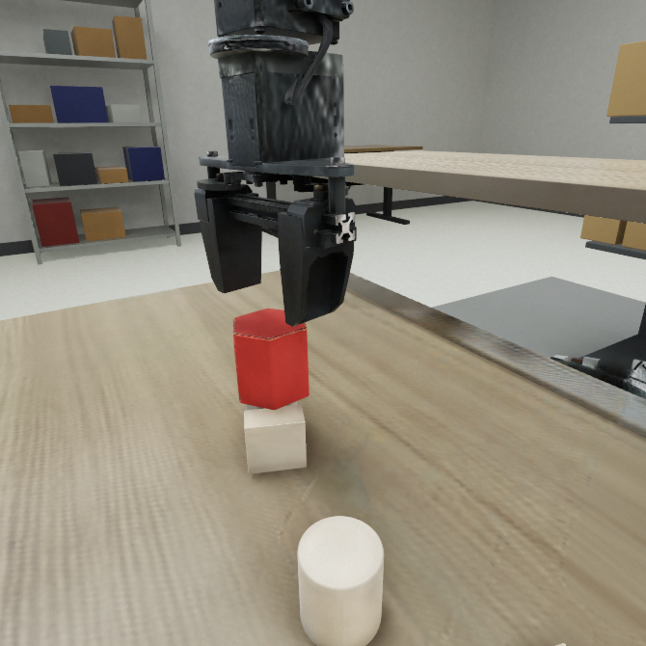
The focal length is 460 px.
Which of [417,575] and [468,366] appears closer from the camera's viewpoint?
[417,575]

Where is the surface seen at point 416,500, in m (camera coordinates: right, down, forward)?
(0.044, 0.083, 0.217)

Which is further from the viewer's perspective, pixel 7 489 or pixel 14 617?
pixel 7 489

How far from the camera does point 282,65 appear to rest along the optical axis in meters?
0.17

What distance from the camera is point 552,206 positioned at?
24.5 centimetres

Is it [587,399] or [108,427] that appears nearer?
[108,427]

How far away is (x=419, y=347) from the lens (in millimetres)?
364

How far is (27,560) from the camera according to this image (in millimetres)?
191

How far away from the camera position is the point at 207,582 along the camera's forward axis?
18.1cm

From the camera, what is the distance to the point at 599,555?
188mm

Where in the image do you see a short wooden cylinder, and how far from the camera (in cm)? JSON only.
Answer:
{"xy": [335, 597], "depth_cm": 14.5}

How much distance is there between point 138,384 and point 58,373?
6.6cm

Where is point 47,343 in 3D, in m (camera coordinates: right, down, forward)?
(-0.228, 0.017, 0.382)

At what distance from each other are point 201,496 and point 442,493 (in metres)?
0.12

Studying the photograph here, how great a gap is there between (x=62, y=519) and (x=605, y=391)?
0.32 metres

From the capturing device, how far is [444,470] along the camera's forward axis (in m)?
0.24

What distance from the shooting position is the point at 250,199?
0.684 feet

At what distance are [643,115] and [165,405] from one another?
1.61 meters
